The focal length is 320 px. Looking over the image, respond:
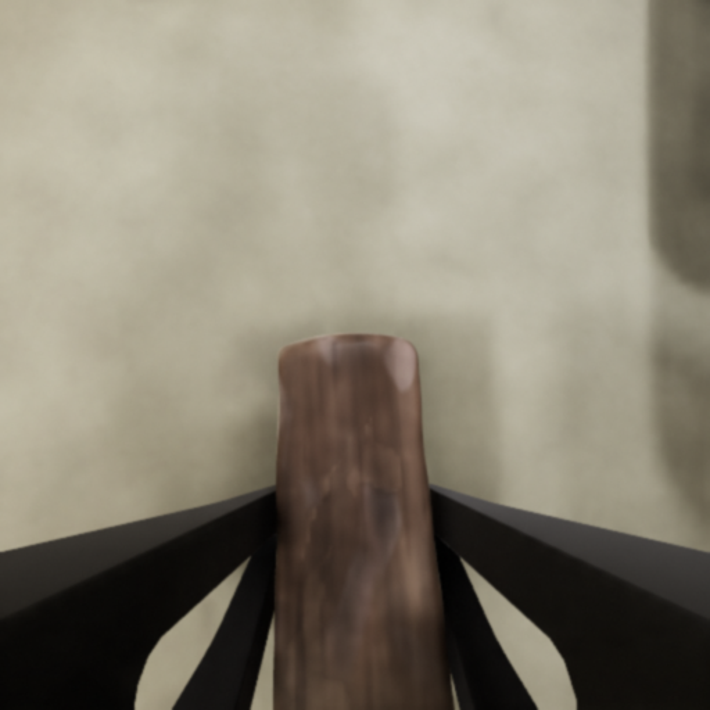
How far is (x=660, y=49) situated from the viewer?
12.8 cm

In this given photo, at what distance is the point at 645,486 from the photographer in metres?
0.11

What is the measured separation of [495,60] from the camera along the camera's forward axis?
12.2cm

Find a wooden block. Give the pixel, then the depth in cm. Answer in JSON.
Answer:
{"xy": [336, 590], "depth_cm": 6.4}

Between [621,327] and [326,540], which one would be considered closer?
[326,540]

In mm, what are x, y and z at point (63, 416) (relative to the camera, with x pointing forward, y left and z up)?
(98, 90, -19)

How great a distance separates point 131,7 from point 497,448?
20.2cm

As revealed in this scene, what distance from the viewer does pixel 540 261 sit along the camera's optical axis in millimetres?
114

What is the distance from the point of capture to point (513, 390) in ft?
0.35

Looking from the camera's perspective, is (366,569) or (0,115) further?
(0,115)

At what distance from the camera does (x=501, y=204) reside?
11.6 centimetres

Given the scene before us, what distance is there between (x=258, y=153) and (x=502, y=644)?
0.18m

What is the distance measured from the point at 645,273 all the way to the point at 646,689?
0.14 metres

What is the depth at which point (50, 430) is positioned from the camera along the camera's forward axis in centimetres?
9.8

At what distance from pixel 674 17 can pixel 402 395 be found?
7.76 inches

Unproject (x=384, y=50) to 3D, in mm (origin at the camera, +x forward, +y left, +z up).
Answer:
(120, -11, 114)

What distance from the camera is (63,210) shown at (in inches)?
4.16

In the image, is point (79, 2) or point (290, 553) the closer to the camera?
point (290, 553)
